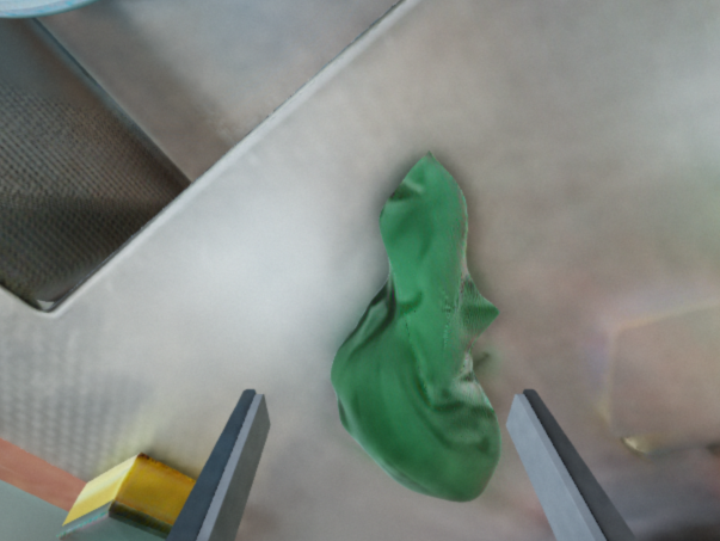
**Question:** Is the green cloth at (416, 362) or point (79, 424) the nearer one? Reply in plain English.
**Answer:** The green cloth at (416, 362) is nearer.

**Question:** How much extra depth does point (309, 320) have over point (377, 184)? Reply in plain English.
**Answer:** Close to 0.035 m.

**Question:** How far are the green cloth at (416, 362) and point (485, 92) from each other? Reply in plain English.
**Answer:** The distance is about 0.117 m.

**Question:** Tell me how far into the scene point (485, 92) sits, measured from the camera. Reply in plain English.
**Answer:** The camera is 0.126 m from point (485, 92).

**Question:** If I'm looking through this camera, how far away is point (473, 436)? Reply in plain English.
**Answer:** Point (473, 436) sits about 0.144 m away.

